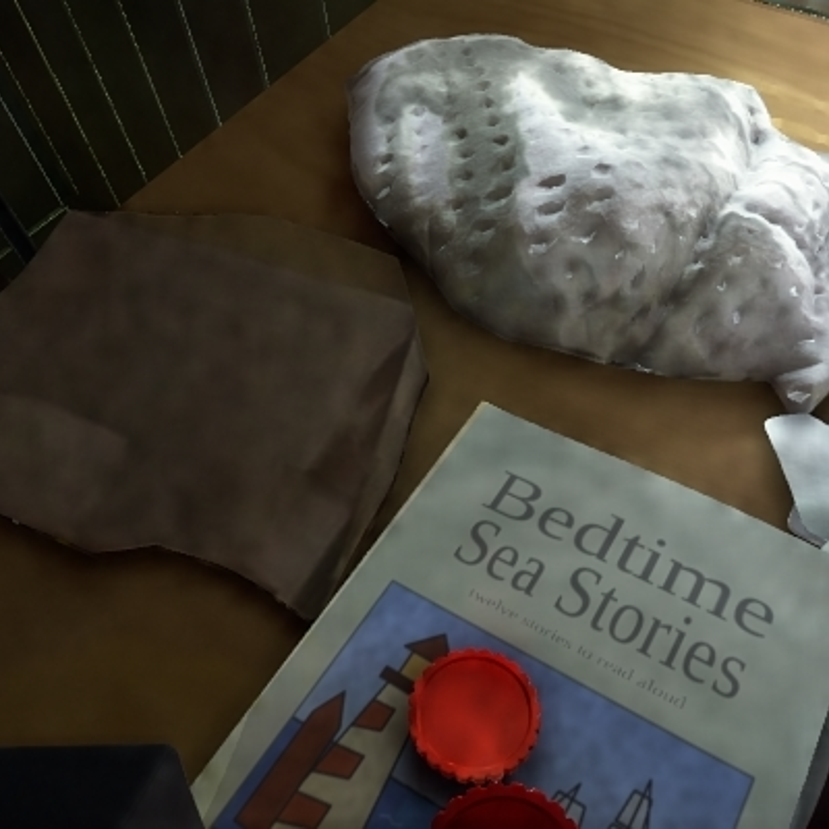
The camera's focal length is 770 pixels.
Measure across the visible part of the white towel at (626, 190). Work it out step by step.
Physical size ≈ 12.3 cm
Opposite edges: (583, 358), (657, 74)
Size in the image = √((657 − 583)² + (358 − 74)²) = 293 px
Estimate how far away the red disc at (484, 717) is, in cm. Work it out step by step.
Physical size ≈ 3.3 cm
Opposite edges: (408, 717), (538, 717)
Size in the image = 538 − 408 = 130 px
Depth = focal length × physical size ÷ size in the image = 770 × 3.3 ÷ 130 = 19.5 cm
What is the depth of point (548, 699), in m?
0.199
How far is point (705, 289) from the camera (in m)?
0.276
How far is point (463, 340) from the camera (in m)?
0.302
